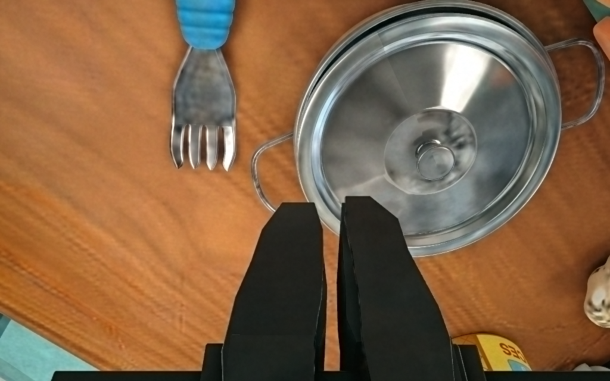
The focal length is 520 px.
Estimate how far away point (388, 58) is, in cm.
17.8
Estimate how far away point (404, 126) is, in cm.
18.6
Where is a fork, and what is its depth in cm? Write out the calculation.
Position in the image: (190, 95)
Edge pixels: (172, 85), (234, 85)
Apparent span = 234 - 172 = 62 px
Physical span ≈ 2.4 cm
Distance = focal length · physical span / apparent span = 520 · 2.4 / 62 = 20.1 cm
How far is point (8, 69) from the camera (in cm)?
19.9
